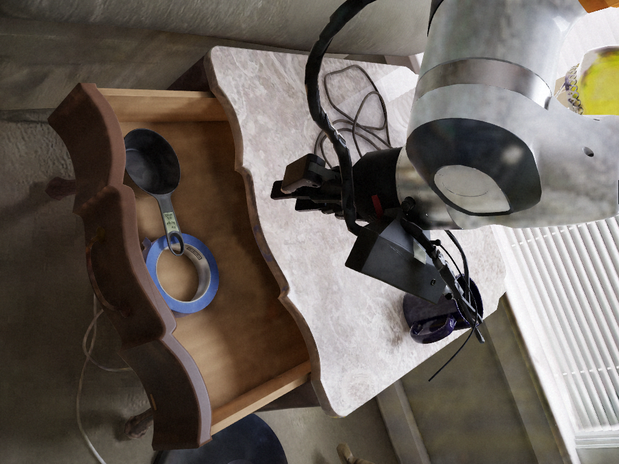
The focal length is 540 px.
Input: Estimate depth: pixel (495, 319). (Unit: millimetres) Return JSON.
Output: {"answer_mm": 1305}
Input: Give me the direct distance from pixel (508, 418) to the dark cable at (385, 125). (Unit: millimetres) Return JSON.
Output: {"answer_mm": 818}
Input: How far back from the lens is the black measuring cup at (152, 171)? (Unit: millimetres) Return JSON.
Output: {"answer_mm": 739}
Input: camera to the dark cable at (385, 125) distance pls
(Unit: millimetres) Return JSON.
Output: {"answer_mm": 989}
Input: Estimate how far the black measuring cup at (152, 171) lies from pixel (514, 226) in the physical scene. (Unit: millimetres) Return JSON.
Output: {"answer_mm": 490}
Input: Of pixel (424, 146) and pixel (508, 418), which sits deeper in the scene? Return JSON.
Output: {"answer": "pixel (508, 418)"}
